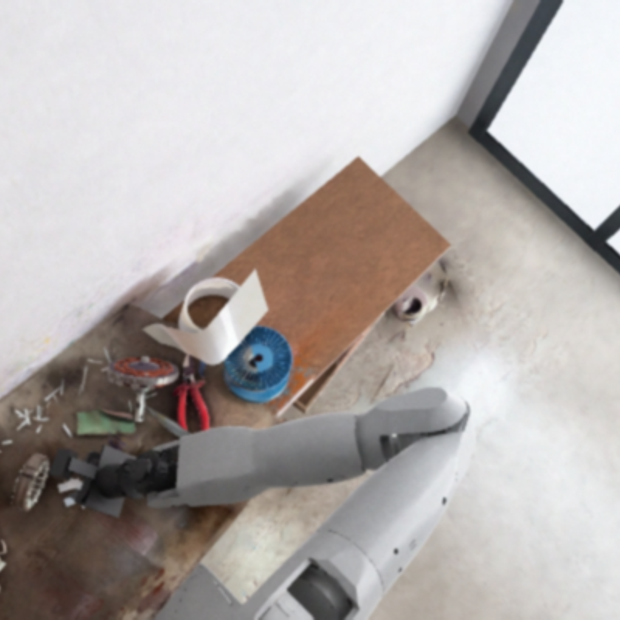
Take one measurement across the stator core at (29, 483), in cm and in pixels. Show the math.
Actual size ~ 9.2 cm
Endpoints: (21, 509), (39, 454)
Apparent size = sqrt((39 - 21)**2 + (509 - 454)**2) = 58 px
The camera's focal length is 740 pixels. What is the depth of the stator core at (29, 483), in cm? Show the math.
Distance = focal length * actual size / apparent size = 740 * 9.2 / 58 = 117.4 cm
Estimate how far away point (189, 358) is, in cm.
145.1
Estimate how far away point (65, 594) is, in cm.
126.4
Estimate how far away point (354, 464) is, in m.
1.093
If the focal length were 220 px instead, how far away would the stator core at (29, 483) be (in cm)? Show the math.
Distance = focal length * actual size / apparent size = 220 * 9.2 / 58 = 34.9 cm
